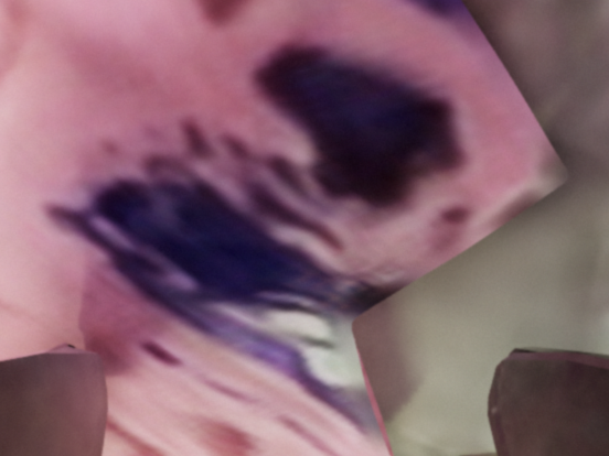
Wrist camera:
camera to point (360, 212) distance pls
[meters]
0.10

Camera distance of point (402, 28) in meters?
0.09

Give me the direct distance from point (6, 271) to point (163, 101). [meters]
0.03

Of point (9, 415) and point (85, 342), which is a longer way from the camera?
point (85, 342)

